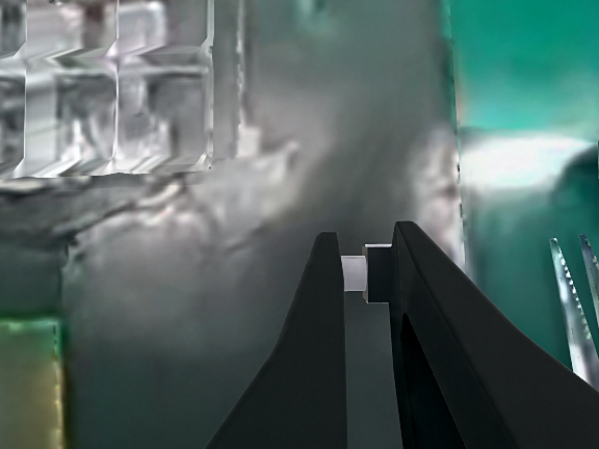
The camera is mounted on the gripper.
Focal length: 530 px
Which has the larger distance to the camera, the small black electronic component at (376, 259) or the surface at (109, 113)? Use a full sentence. Between the small black electronic component at (376, 259) and the surface at (109, 113), the greater distance from the camera belongs to the surface at (109, 113).
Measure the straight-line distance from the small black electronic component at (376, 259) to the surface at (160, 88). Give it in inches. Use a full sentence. From the small black electronic component at (376, 259) to the surface at (160, 88) it is 2.4 inches.
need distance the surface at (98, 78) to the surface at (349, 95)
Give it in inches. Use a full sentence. The distance of the surface at (98, 78) from the surface at (349, 95) is about 2.1 inches.
